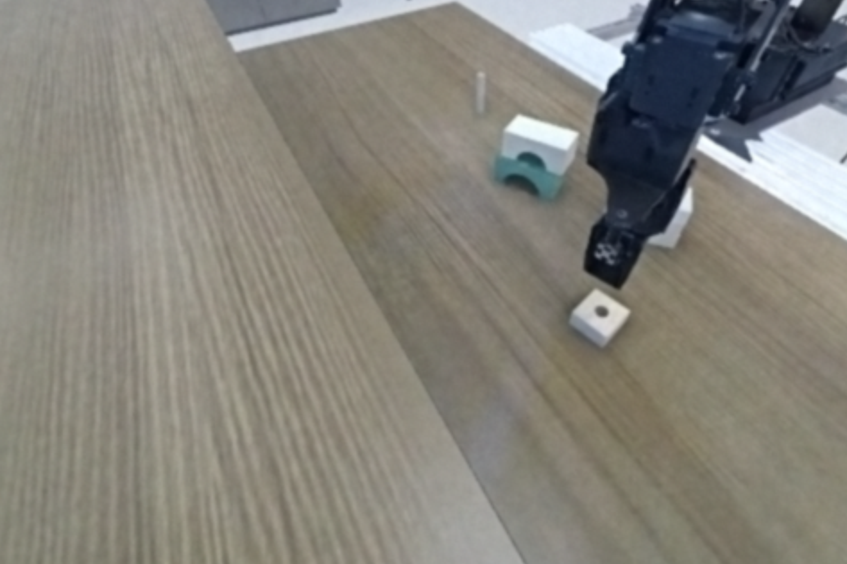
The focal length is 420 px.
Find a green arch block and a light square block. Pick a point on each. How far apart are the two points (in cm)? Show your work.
Green arch block: pixel (523, 163), depth ≈ 39.3 cm
Light square block: pixel (586, 319), depth ≈ 29.8 cm
Offset in the image plane ≈ 13.1 cm
Depth offset = 39.3 - 29.8 = 9.5 cm
Distance = sqrt(offset in the image plane^2 + depth offset^2) = sqrt(13.1^2 + 9.5^2) = 16.2 cm
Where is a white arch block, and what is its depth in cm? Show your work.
Position in the image: (541, 133)
Opposite edges: (503, 132), (574, 156)
Size in the image = sqrt((574 - 503)^2 + (156 - 132)^2) = 75 px
Real size ≈ 6.7 cm
Depth = focal length * real size / size in the image = 420 * 6.7 / 75 = 37.5 cm
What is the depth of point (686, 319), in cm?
31.5
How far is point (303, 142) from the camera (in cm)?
47.2
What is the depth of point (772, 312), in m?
0.318
